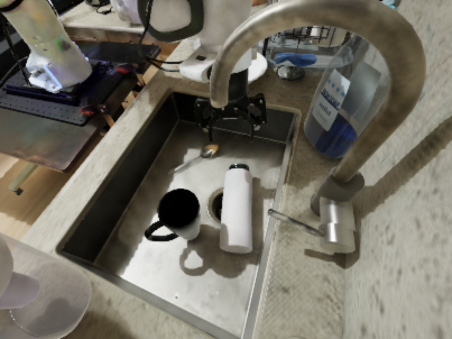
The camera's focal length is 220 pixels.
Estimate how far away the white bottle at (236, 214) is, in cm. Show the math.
True size ≈ 22.5 cm
Edges: (236, 163), (236, 252)
Size in pixels = 252 - 163 = 89 px
Distance = focal length × true size / size in pixels = 220 × 22.5 / 89 = 55.6 cm
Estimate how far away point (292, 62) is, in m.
0.58
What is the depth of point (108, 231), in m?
0.59
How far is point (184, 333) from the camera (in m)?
0.34
